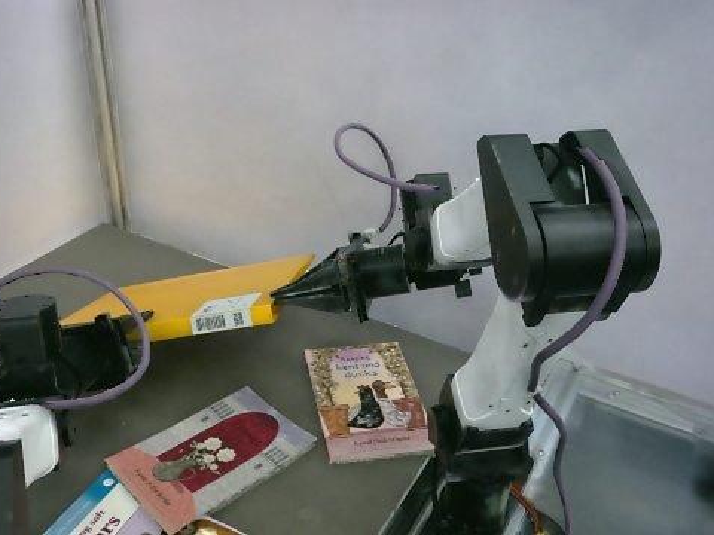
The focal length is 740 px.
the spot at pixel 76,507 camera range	743 mm.
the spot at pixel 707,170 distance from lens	817 mm.
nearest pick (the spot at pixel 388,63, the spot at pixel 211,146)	The spot at pixel 388,63.
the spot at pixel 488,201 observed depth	531 mm.
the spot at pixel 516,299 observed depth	495 mm.
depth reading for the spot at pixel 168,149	1186 mm.
